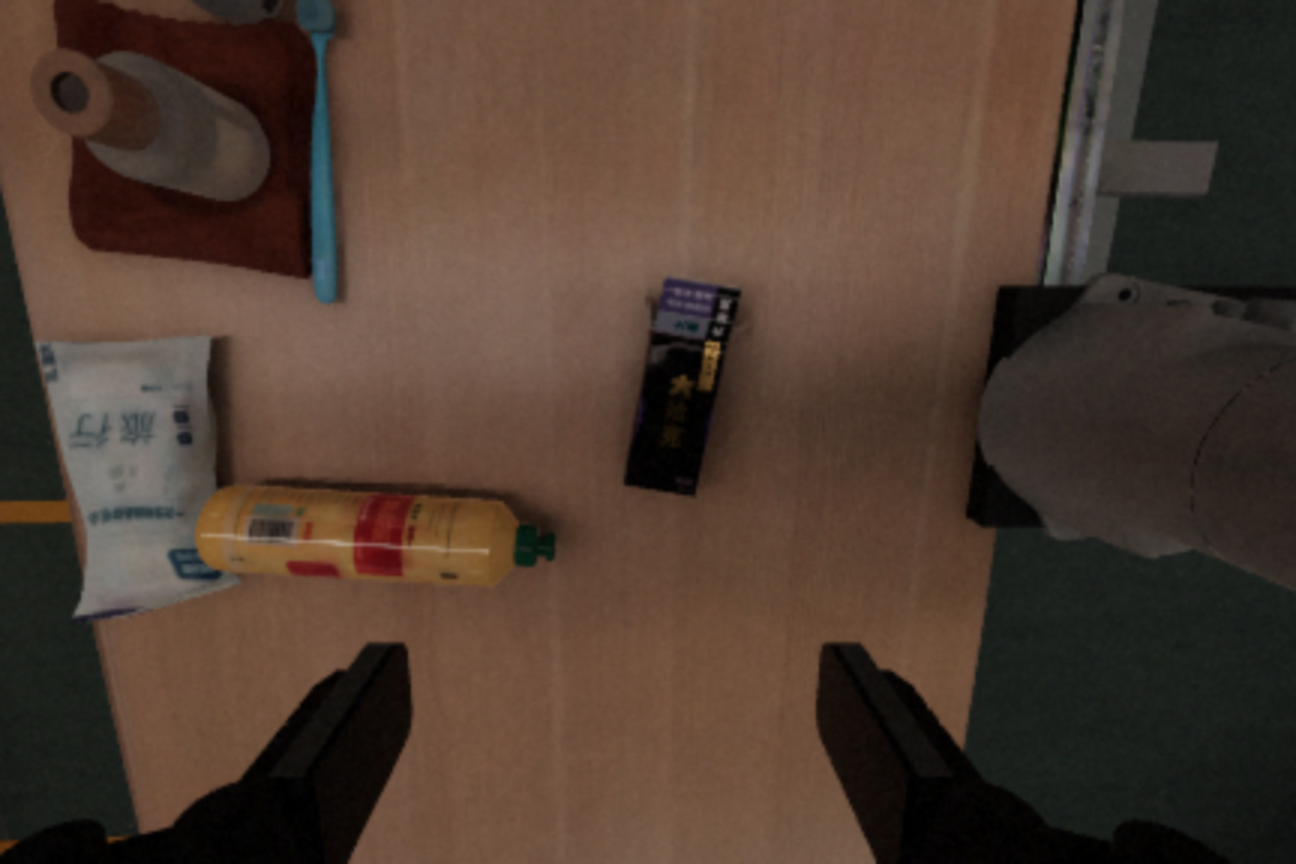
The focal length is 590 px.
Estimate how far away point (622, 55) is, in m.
0.375
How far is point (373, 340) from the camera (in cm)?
41.3
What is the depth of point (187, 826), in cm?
7.5
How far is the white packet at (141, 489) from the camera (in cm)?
40.7
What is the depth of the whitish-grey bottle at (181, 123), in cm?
31.6
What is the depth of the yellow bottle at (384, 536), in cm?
37.9
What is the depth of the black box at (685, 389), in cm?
39.2
